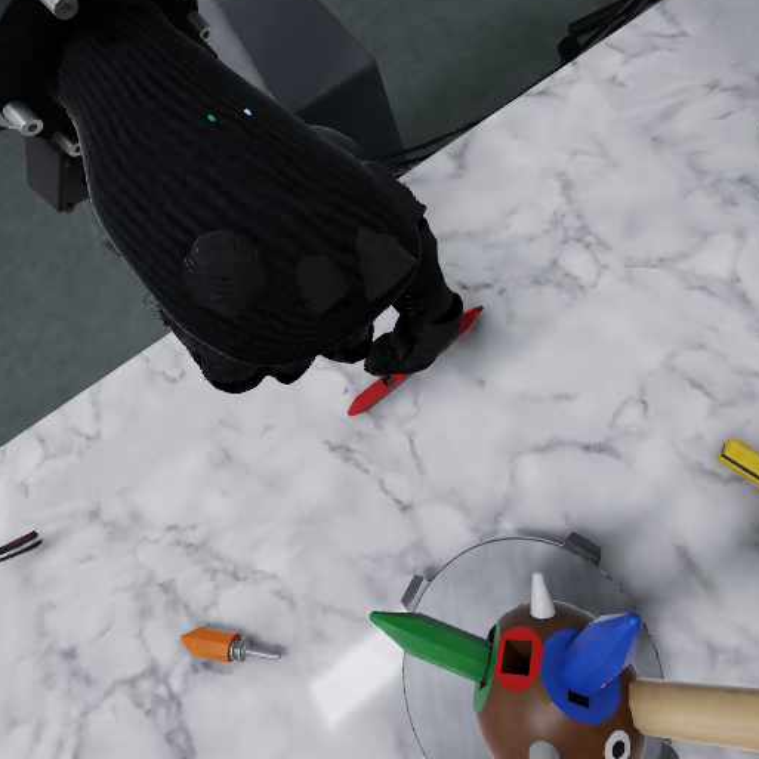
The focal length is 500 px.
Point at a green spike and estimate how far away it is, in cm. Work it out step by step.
Position in the image: (460, 660)
Edge pixels: (369, 614), (489, 664)
Size in the image = √((489 − 369)² + (664 − 614)²) = 130 px
Physical size ≈ 4.6 cm
Depth = focal length × physical size / size in the image = 500 × 4.6 / 130 = 17.7 cm
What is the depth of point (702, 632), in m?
0.269
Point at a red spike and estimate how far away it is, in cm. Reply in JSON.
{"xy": [375, 394], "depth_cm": 34.2}
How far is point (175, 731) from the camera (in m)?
0.305
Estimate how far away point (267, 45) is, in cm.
64.4
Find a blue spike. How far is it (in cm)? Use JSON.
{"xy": [586, 654], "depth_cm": 14.4}
